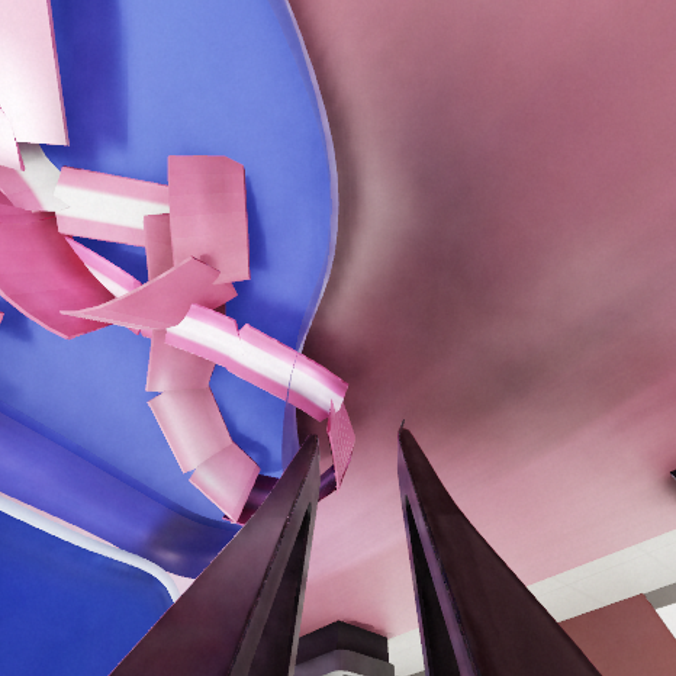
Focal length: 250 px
Measured sideways from the fingers, the position of pixel (184,509) is 10.6 centimetres left.
Measured sideways from the fingers, the position of pixel (193,527) is 10.1 centimetres left.
Measured sideways from the fingers, the position of pixel (334,630) is 2.5 centimetres left.
Depth-wise, along the approach, pixel (334,630) lies in front of the fingers by 1.8 centimetres.
